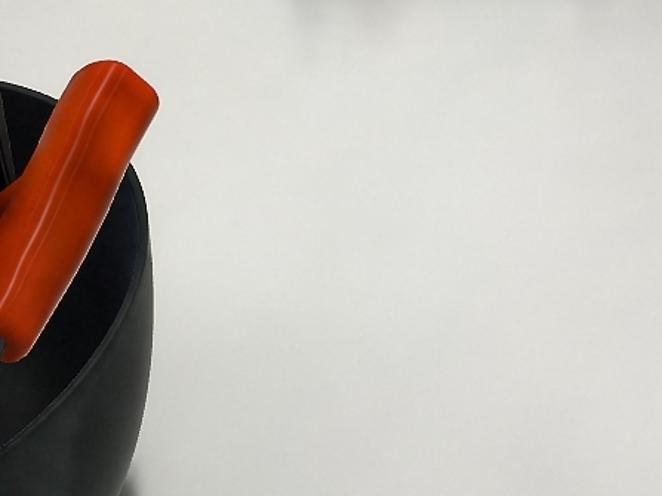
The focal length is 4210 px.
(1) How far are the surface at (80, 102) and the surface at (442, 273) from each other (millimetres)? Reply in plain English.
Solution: From the surface at (80, 102) to the surface at (442, 273) it is 143mm.
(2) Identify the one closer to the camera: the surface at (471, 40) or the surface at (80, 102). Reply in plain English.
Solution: Depth-wise, of the surface at (471, 40) and the surface at (80, 102), the nearer is the surface at (80, 102).
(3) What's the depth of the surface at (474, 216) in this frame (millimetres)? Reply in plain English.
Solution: Seen from the camera, the surface at (474, 216) lies at a depth of 978mm.
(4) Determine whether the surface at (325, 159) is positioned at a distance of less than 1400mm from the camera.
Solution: yep
